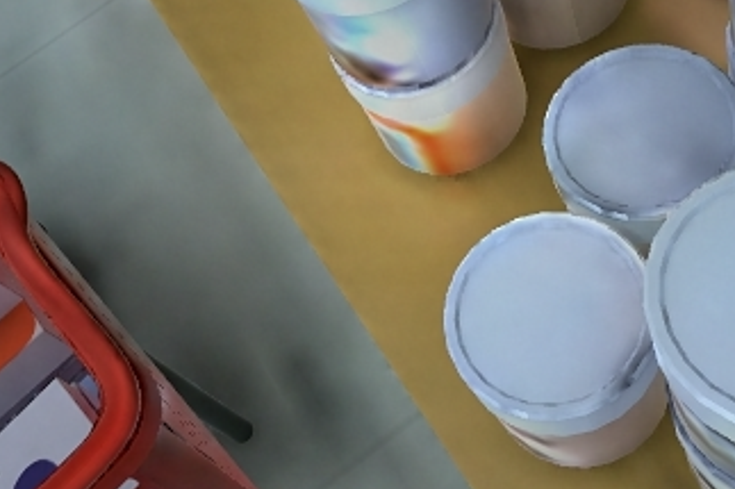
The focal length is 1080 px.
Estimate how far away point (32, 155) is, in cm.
148.1
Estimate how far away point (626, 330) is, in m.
0.25
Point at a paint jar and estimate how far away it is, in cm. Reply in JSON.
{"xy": [588, 362], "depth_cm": 25.2}
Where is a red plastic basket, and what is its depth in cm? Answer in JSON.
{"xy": [133, 401], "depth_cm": 40.2}
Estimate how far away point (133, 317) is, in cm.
130.3
